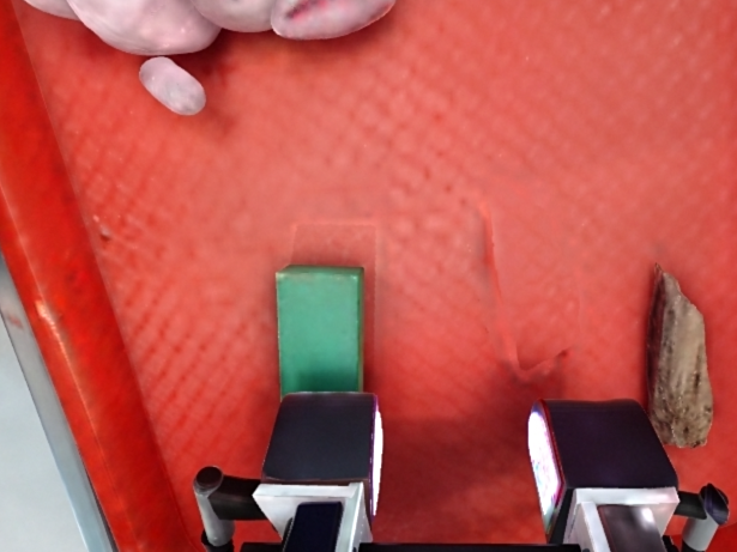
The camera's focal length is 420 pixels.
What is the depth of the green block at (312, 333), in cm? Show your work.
Physical size ≈ 3.0 cm
Edges: (278, 333), (364, 333)
Size in the image = 364 - 278 = 86 px
Depth = focal length * physical size / size in the image = 420 * 3.0 / 86 = 14.7 cm
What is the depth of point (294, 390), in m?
0.152
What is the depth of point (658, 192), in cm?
15.1
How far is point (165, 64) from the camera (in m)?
0.116
